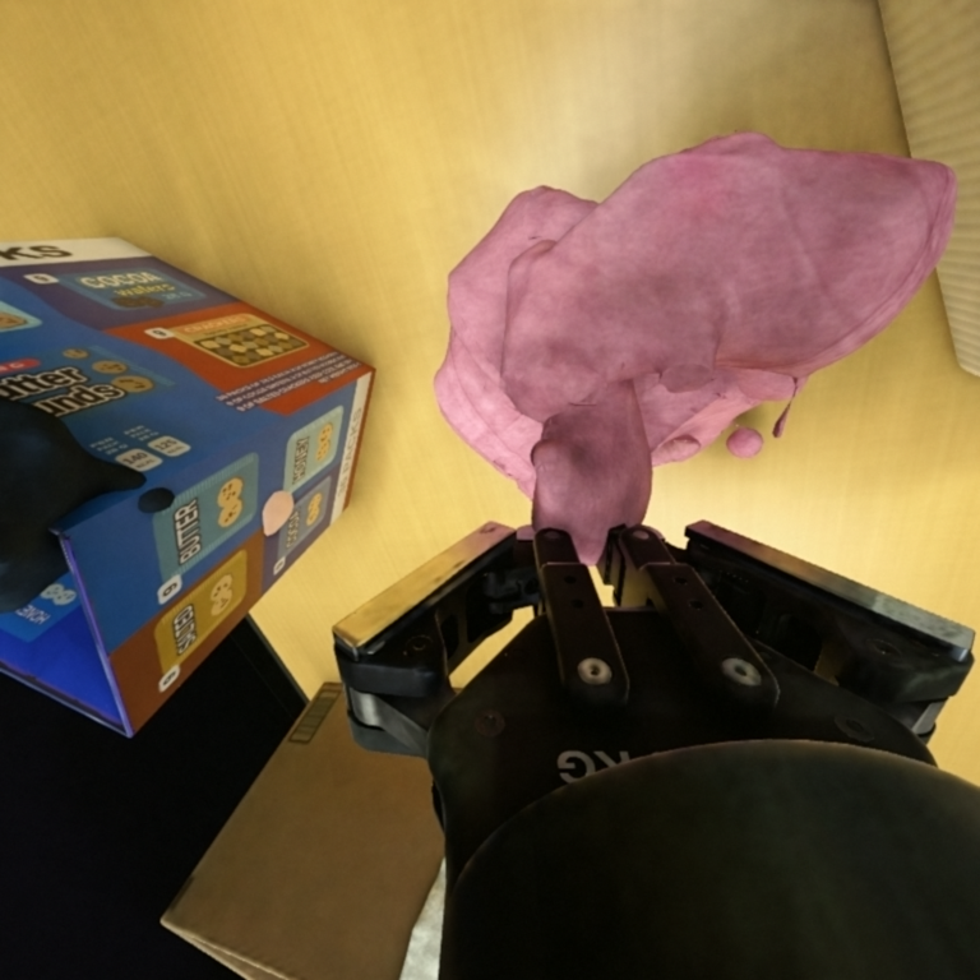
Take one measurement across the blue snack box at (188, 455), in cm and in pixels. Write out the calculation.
True span ~ 29.2 cm
Endpoints: (188, 273), (188, 675)
Span in the image = 675 - 273 = 402 px
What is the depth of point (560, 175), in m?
0.24
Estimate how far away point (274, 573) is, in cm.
31.4
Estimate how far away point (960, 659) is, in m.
0.08
